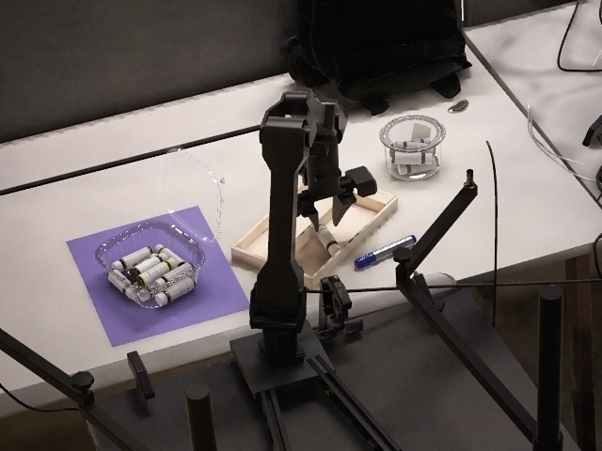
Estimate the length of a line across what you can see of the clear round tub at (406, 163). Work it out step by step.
Actual size ~ 10.7 cm
Edge pixels: (385, 157), (441, 148)
Size in pixels = sqrt((441 - 385)**2 + (157 - 148)**2) = 57 px
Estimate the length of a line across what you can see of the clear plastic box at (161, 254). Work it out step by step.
Actual size ~ 16.0 cm
Edge pixels: (117, 283), (190, 236)
Size in pixels = sqrt((190 - 117)**2 + (283 - 236)**2) = 87 px
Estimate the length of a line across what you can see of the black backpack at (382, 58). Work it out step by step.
Actual size ~ 37.2 cm
Edge pixels: (285, 58), (466, 58)
Size in pixels = 466 - 285 = 181 px
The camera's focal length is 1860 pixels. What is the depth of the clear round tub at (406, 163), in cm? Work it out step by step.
Distance from the camera = focal length * actual size / size in pixels = 1860 * 10.7 / 57 = 349.2 cm
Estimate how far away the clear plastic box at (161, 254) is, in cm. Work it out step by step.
Distance from the camera = focal length * actual size / size in pixels = 1860 * 16.0 / 87 = 342.1 cm
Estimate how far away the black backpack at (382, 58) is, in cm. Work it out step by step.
Distance from the camera = focal length * actual size / size in pixels = 1860 * 37.2 / 181 = 382.3 cm
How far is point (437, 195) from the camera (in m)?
3.53
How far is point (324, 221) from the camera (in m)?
3.47
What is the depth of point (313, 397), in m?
3.07
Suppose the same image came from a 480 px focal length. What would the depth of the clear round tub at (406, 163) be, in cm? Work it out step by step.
Distance from the camera = focal length * actual size / size in pixels = 480 * 10.7 / 57 = 90.1 cm
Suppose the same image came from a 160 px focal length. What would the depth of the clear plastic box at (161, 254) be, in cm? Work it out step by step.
Distance from the camera = focal length * actual size / size in pixels = 160 * 16.0 / 87 = 29.4 cm
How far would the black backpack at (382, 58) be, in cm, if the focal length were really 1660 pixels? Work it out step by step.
Distance from the camera = focal length * actual size / size in pixels = 1660 * 37.2 / 181 = 341.2 cm
